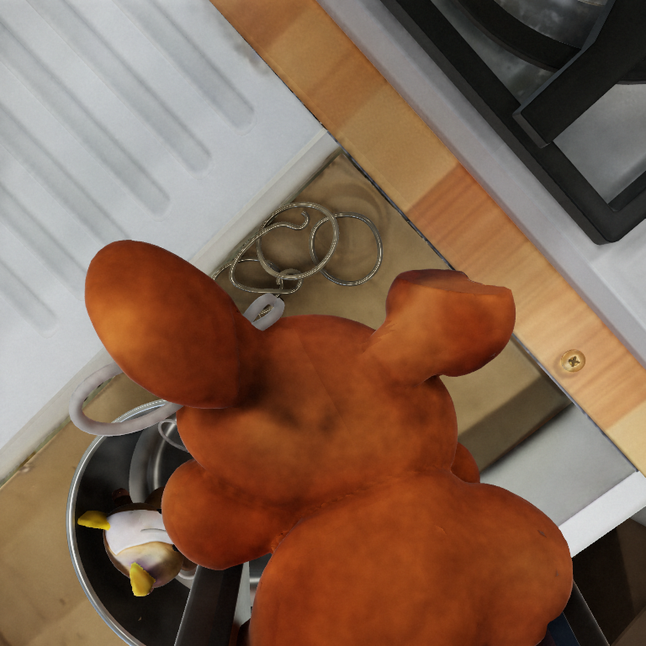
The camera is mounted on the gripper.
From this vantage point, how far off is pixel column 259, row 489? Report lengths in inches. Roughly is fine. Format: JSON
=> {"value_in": 3}
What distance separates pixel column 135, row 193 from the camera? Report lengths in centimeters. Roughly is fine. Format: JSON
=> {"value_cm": 19}
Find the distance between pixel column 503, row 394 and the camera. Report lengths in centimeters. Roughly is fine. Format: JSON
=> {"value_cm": 27}
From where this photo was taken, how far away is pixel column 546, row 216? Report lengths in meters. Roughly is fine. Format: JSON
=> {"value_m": 0.16}
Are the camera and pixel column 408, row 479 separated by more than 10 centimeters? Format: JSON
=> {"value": false}
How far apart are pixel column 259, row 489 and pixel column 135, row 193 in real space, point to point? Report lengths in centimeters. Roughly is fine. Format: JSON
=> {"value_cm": 13}
